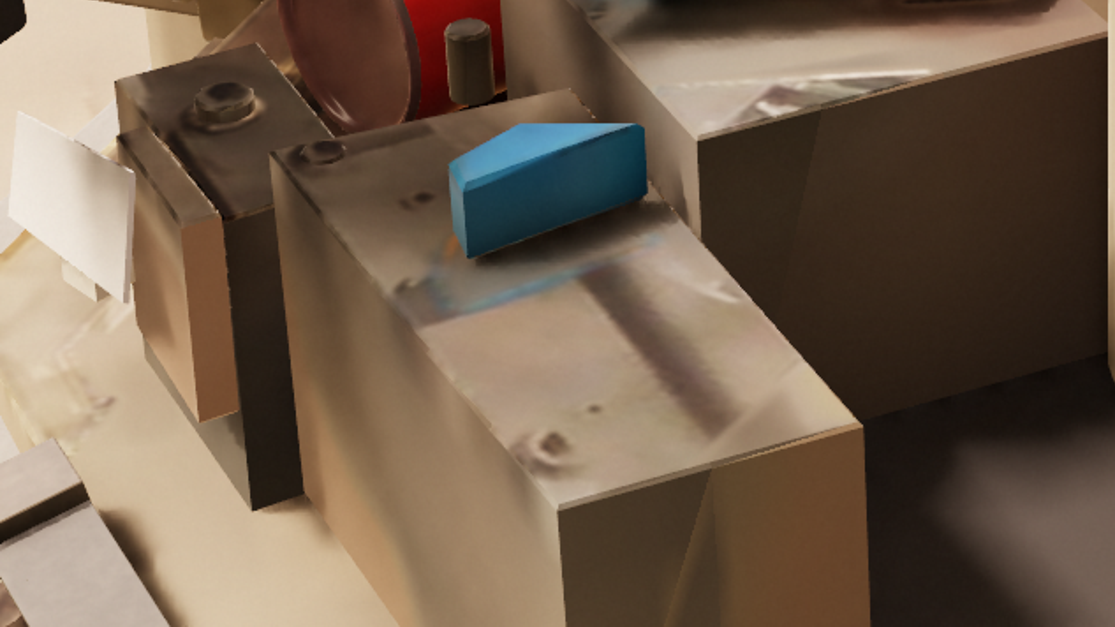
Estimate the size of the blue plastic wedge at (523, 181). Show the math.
True size ~ 5.0 cm
Opposite edges: (451, 207), (644, 139)
Size in the image = sqrt((644 - 451)**2 + (207 - 139)**2) = 205 px
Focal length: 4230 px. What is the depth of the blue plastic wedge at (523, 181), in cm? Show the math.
Depth = focal length * true size / size in the image = 4230 * 5.0 / 205 = 103.2 cm
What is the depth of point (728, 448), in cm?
92.1
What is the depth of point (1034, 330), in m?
1.06
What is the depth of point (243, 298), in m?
1.07
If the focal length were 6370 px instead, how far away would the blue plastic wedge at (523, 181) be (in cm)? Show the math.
Depth = focal length * true size / size in the image = 6370 * 5.0 / 205 = 155.4 cm
